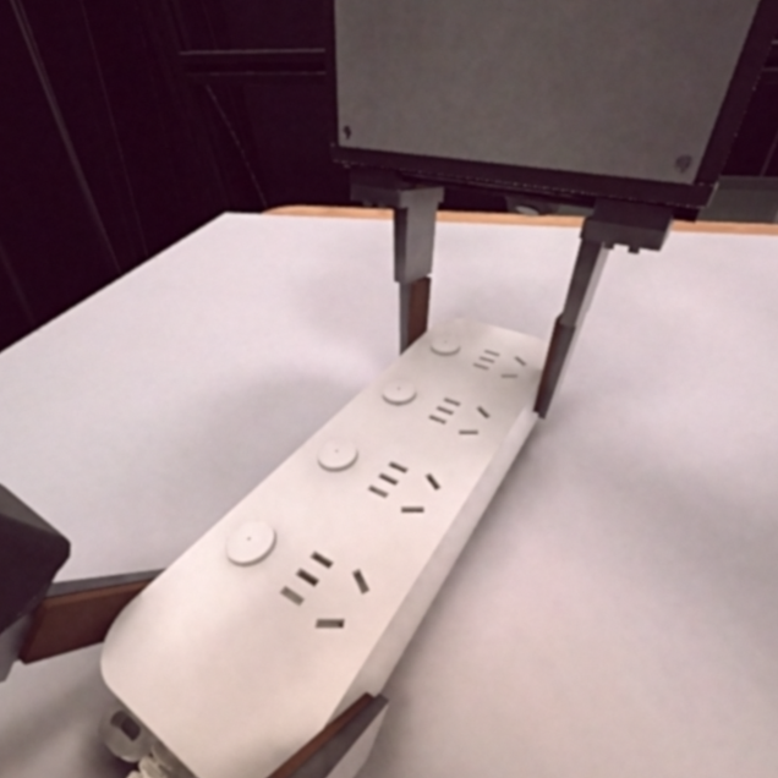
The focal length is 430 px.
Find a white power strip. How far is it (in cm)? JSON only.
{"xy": [297, 596], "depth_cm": 12.3}
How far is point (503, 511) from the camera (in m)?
0.180
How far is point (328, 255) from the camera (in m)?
0.386
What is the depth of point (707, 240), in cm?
39.2
